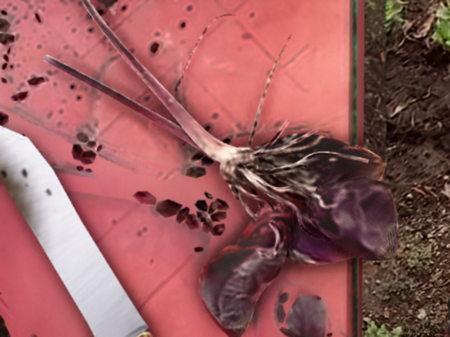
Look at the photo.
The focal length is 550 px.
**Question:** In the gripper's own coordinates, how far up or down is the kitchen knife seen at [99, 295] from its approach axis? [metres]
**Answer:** down by 0.148 m

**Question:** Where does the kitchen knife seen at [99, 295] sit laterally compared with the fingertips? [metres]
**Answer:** left by 0.079 m

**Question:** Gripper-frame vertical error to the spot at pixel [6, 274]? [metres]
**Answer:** down by 0.141 m

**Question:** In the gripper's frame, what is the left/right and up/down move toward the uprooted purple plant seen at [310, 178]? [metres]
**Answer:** right by 0.047 m / down by 0.087 m

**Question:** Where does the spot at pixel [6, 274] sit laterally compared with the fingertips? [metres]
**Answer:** left by 0.136 m

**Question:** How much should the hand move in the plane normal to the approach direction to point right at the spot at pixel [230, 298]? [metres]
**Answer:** left by 0.001 m / down by 0.145 m

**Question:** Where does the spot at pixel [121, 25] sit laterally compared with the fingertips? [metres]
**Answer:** left by 0.068 m

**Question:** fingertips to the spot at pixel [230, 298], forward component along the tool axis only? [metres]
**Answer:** 0.173 m

